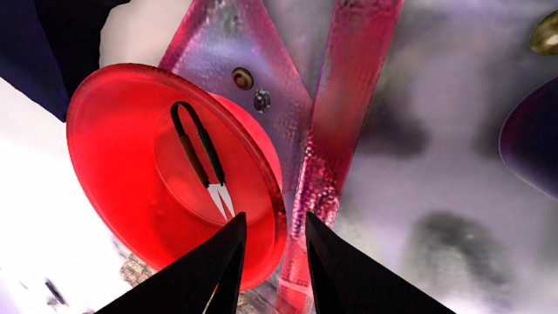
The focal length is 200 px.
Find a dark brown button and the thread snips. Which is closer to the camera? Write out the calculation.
Dark brown button: pixel (242, 73), depth ≈ 12.1 cm
Thread snips: pixel (194, 161), depth ≈ 15.9 cm
Depths: 12.1 < 15.9
Closer to the camera: dark brown button
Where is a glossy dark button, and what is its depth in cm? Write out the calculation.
Pixel: (261, 96)
Opposite edges: (261, 88), (261, 113)
Size in the image = 113 − 88 = 25 px
Actual size ≈ 1.5 cm
Distance from the camera = focal length × actual size / size in the image = 200 × 1.5 / 25 = 12.0 cm
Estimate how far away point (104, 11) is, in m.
0.138
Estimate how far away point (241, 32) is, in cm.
11.9
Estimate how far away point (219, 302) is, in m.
0.082
